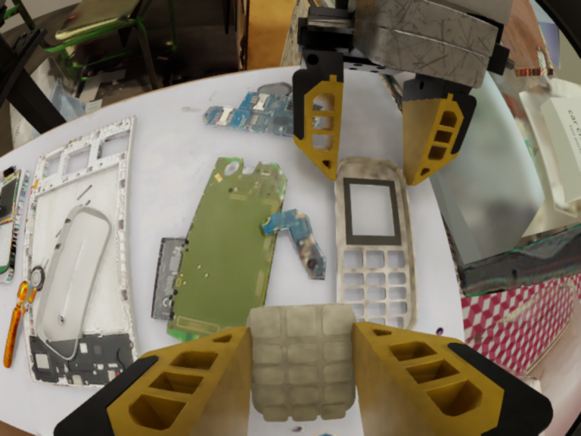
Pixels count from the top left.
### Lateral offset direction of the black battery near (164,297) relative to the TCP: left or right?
That's left.

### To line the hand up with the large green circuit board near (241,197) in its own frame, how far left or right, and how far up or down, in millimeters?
To line the gripper up with the large green circuit board near (241,197) in its own frame, it should move 35 millimeters to the left and 23 millimeters up.

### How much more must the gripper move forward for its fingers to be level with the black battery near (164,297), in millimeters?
Approximately 51 millimeters.

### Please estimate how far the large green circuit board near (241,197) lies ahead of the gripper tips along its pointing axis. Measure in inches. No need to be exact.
The large green circuit board near (241,197) is 4 inches ahead.

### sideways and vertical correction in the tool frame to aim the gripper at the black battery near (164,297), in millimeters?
Aligning the claw with the black battery near (164,297) in the gripper's frame takes 81 millimeters to the left and 26 millimeters down.

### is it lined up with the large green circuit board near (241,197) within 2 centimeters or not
No

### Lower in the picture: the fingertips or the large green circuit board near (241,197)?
The fingertips are lower in the picture.

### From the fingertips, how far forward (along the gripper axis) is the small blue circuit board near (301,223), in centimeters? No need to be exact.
About 8 centimeters, forward only.

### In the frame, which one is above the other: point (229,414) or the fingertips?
In the frame, the fingertips are above point (229,414).

